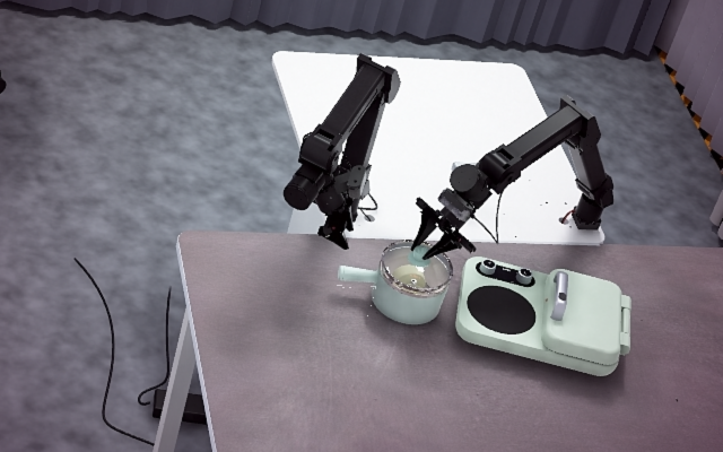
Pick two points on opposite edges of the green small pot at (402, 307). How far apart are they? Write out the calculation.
Physical size ≈ 23.2 cm
Edges: (337, 275), (440, 307)
Size in the image = √((440 − 337)² + (307 − 275)²) = 108 px
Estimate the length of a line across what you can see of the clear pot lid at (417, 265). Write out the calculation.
Physical size ≈ 15.8 cm
Edges: (380, 259), (452, 272)
Size in the image = √((452 − 380)² + (272 − 259)²) = 73 px
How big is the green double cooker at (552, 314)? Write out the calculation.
Physical size ≈ 37.8 cm
Edges: (459, 291), (630, 335)
Size in the image = √((630 − 459)² + (335 − 291)²) = 177 px
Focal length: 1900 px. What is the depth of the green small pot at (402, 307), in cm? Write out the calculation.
Depth = focal length × physical size ÷ size in the image = 1900 × 23.2 ÷ 108 = 408.1 cm
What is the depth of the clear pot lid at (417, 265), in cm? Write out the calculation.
Depth = focal length × physical size ÷ size in the image = 1900 × 15.8 ÷ 73 = 411.2 cm
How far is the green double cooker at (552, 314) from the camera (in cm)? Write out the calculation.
Depth = focal length × physical size ÷ size in the image = 1900 × 37.8 ÷ 177 = 405.8 cm
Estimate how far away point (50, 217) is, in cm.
525.3
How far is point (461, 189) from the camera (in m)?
3.96
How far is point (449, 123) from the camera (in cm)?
469.4
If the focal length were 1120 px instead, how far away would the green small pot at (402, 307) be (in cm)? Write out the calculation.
Depth = focal length × physical size ÷ size in the image = 1120 × 23.2 ÷ 108 = 240.6 cm
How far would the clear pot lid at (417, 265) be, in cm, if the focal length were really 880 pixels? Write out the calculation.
Depth = focal length × physical size ÷ size in the image = 880 × 15.8 ÷ 73 = 190.5 cm
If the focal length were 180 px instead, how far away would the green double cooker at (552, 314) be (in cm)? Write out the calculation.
Depth = focal length × physical size ÷ size in the image = 180 × 37.8 ÷ 177 = 38.4 cm
